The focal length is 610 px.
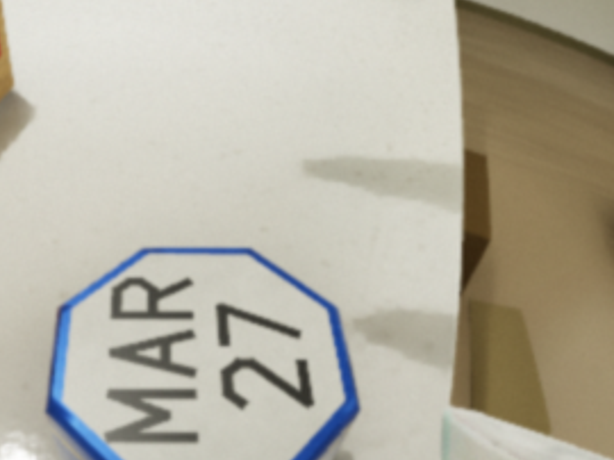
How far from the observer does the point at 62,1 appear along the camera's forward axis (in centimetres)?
28.8

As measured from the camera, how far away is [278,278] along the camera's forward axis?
0.389ft

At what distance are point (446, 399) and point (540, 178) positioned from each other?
186.3 centimetres

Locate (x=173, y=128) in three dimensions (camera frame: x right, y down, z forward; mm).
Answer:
(-46, -37, 213)

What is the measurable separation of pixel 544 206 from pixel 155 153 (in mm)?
1735

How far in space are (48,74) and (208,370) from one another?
18.1cm

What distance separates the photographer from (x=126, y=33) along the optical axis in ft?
0.87

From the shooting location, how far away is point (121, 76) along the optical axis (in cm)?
23.5

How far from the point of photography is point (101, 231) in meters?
0.17

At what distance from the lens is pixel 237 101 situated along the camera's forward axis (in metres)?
0.23

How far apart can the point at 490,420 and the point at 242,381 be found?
0.04 meters

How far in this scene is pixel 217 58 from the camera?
25.7cm

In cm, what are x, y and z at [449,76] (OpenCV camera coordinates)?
(7.1, -7.4, 28.6)

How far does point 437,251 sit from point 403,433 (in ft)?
0.22

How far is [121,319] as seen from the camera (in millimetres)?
104

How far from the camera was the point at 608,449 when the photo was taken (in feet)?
3.84

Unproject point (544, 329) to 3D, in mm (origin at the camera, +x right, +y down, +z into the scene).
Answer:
(580, 215, 1384)
